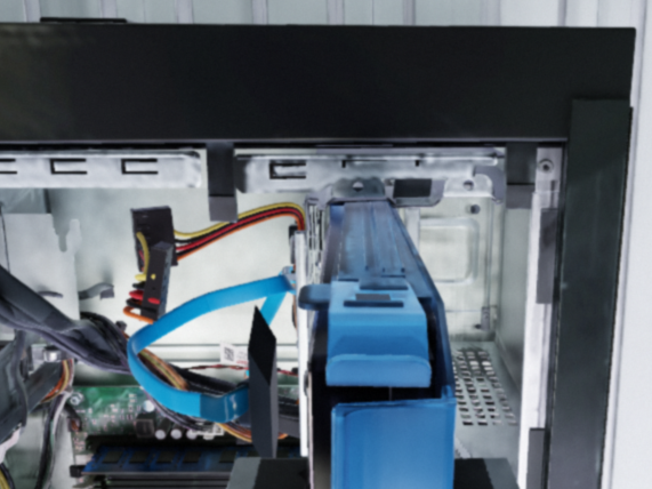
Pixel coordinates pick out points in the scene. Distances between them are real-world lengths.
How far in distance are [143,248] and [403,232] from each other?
0.100 m

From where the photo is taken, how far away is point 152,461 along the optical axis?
0.389 meters

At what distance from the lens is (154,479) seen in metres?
0.410

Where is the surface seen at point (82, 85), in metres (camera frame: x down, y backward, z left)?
(-0.047, -0.208, 0.072)

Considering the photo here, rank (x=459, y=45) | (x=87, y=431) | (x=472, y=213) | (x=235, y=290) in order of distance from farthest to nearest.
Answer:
(x=87, y=431) > (x=472, y=213) > (x=235, y=290) > (x=459, y=45)

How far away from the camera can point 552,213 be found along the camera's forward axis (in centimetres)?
21.5

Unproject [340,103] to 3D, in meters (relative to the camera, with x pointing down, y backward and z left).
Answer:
(-0.042, -0.206, -0.004)

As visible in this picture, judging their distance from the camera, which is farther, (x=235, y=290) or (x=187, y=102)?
(x=235, y=290)

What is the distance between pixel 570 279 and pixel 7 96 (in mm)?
180

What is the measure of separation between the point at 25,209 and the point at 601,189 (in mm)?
282

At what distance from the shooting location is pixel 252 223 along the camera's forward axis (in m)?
0.295

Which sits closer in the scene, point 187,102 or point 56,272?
point 187,102

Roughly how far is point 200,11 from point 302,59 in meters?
0.187

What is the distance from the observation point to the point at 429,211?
384mm

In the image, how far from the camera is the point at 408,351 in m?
0.111

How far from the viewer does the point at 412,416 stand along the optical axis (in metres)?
0.114

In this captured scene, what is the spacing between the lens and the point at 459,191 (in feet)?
0.739
